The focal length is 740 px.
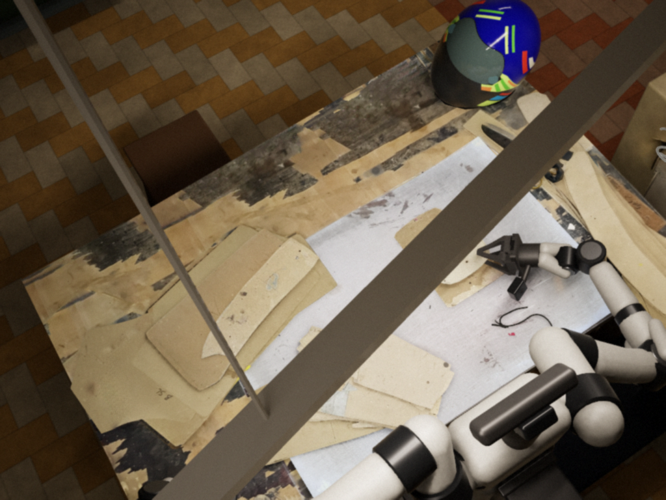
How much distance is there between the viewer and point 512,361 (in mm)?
1703

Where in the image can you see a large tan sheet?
[125, 381]

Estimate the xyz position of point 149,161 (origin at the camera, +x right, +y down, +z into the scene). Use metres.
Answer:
(-0.642, -0.308, 2.572)

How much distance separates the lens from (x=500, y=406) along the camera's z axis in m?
1.089

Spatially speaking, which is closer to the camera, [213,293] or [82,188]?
[213,293]

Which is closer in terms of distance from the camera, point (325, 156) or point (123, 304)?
point (123, 304)

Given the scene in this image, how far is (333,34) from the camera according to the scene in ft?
11.163

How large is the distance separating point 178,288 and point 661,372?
3.629 feet

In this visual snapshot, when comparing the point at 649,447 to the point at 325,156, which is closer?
the point at 325,156

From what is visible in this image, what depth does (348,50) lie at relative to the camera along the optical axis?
3354mm

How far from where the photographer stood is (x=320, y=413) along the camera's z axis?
165.2 cm

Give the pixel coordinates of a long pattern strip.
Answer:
(595,206)

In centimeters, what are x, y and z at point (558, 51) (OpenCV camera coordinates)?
(100.2, -88.0, 327.1)

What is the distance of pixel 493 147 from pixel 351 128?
1.273 ft

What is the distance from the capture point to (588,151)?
194.9cm

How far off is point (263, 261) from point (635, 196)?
3.155 feet

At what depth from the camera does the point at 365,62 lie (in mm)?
3315

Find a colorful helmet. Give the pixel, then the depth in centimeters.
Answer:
(511, 32), 181.3 centimeters

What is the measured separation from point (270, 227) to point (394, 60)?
5.480 ft

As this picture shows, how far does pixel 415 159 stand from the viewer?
1973mm
